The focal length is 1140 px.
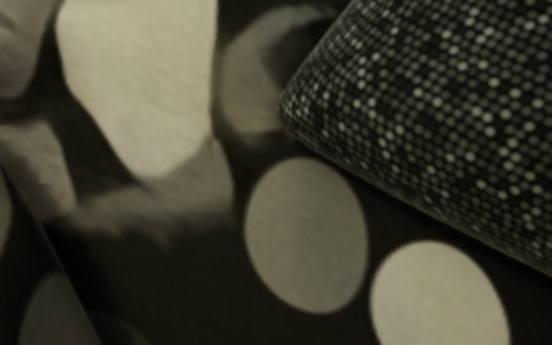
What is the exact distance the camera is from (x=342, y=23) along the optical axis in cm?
53.3

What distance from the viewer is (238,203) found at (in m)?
0.58

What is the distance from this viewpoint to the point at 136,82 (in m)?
0.58

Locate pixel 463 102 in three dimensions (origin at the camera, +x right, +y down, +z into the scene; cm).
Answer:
(7.8, -2.9, 47.7)

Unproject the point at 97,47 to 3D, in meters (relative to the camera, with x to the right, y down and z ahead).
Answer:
(-0.091, -0.064, 0.574)

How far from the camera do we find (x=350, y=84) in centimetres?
51.2

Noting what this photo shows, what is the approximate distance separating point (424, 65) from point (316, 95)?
61mm

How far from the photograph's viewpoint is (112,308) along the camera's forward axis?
0.58m

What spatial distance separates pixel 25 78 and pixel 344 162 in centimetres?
17.7

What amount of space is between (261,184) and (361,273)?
0.07 meters

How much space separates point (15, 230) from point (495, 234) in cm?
21.5

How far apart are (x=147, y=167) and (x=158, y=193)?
14 millimetres

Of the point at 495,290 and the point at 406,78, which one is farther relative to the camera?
the point at 495,290

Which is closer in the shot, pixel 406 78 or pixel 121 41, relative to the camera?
pixel 406 78

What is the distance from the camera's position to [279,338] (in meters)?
0.57

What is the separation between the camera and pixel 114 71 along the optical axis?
574 mm

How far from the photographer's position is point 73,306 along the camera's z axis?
51.8 cm

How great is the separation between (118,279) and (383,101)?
0.17m

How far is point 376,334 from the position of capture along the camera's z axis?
0.57 meters

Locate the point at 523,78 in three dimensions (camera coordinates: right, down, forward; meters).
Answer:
(0.100, -0.038, 0.464)
